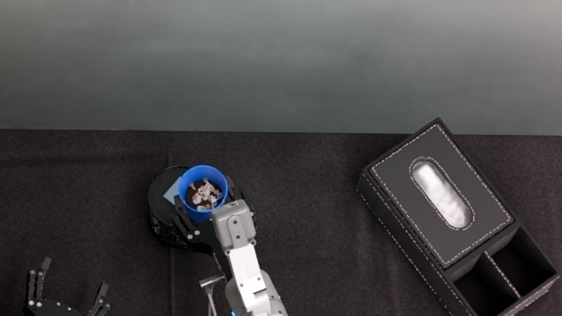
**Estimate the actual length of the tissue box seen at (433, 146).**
~0.16 meters

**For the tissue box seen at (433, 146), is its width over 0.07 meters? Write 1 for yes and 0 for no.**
1

